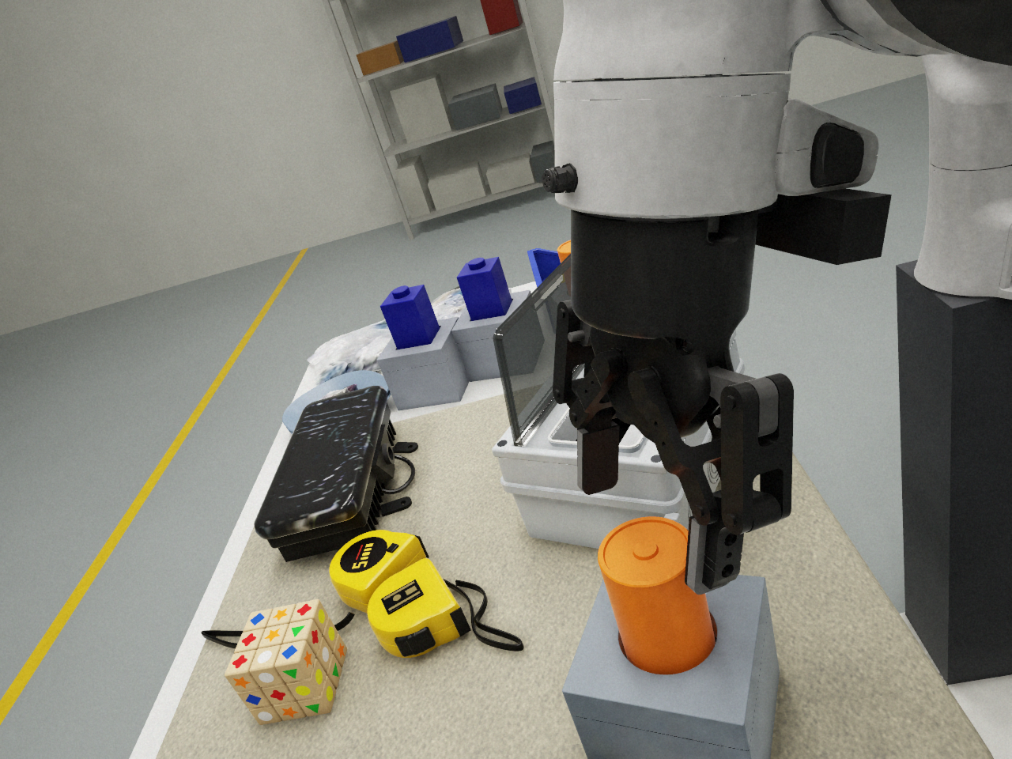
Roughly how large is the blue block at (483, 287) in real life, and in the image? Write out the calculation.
Real size ≈ 8.0 cm
Edges: (475, 258), (493, 317)
Apparent size = √((493 - 475)² + (317 - 258)²) = 62 px
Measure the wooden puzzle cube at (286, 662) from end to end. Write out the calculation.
Real size ≈ 9.0 cm
Edges: (224, 675), (346, 651)
Apparent size = √((346 - 224)² + (675 - 651)²) = 124 px
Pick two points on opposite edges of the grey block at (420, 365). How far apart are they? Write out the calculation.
Real size ≈ 10.6 cm
Edges: (382, 372), (461, 358)
Apparent size = √((461 - 382)² + (372 - 358)²) = 80 px
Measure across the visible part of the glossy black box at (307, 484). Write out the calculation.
Real size ≈ 14.2 cm
Edges: (260, 508), (393, 442)
Apparent size = √((393 - 260)² + (508 - 442)²) = 148 px
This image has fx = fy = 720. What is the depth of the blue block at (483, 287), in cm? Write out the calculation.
Depth = focal length · real size / apparent size = 720 · 8.0 / 62 = 92.9 cm
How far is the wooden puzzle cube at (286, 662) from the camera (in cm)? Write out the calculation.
Depth = focal length · real size / apparent size = 720 · 9.0 / 124 = 52.3 cm
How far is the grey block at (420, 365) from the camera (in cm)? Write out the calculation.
Depth = focal length · real size / apparent size = 720 · 10.6 / 80 = 95.4 cm
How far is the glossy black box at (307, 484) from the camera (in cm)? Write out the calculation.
Depth = focal length · real size / apparent size = 720 · 14.2 / 148 = 69.1 cm
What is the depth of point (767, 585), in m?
0.49
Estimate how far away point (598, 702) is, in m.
0.36
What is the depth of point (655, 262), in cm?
26.6
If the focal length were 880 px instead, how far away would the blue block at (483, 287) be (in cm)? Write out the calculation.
Depth = focal length · real size / apparent size = 880 · 8.0 / 62 = 113.5 cm
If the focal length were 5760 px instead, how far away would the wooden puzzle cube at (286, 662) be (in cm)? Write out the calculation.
Depth = focal length · real size / apparent size = 5760 · 9.0 / 124 = 418.1 cm
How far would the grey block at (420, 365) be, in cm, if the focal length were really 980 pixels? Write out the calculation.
Depth = focal length · real size / apparent size = 980 · 10.6 / 80 = 129.8 cm
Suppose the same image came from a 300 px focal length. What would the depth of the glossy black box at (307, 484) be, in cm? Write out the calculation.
Depth = focal length · real size / apparent size = 300 · 14.2 / 148 = 28.8 cm
